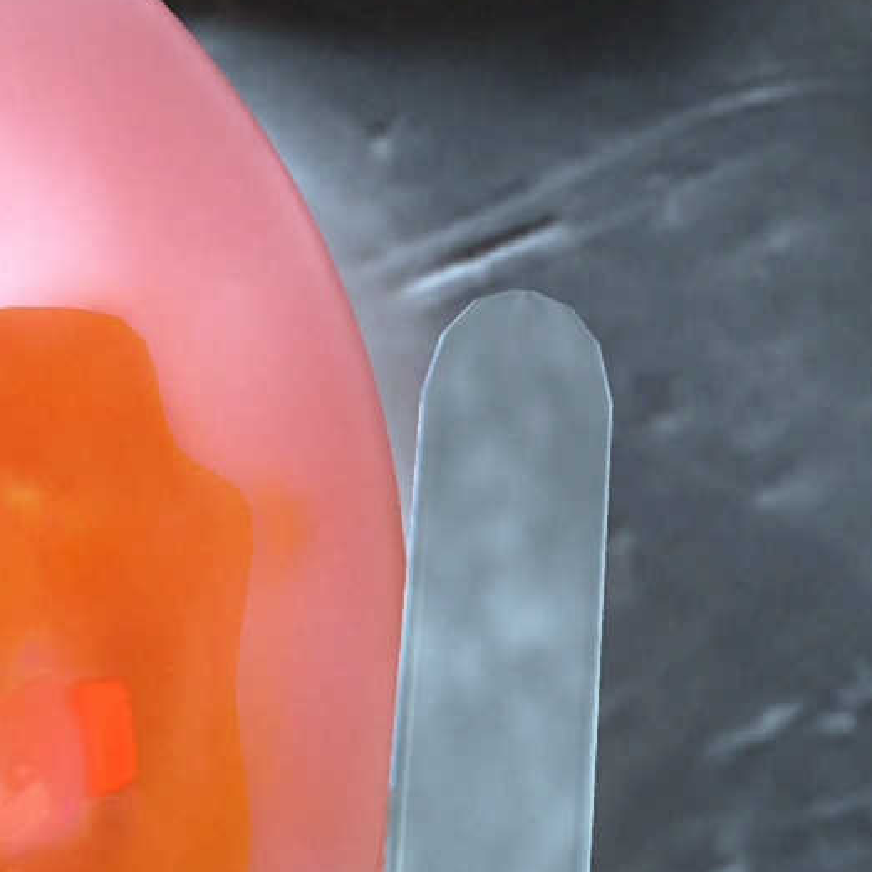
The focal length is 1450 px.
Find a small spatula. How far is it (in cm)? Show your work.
Pixel: (503, 421)
Opposite edges: (400, 634), (600, 645)
Size in the image = √((600 - 400)² + (645 - 634)²) = 200 px
True size ≈ 1.5 cm
Depth = focal length × true size / size in the image = 1450 × 1.5 / 200 = 10.9 cm
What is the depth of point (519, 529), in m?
0.115
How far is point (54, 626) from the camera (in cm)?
17.8
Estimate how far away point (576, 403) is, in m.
0.117
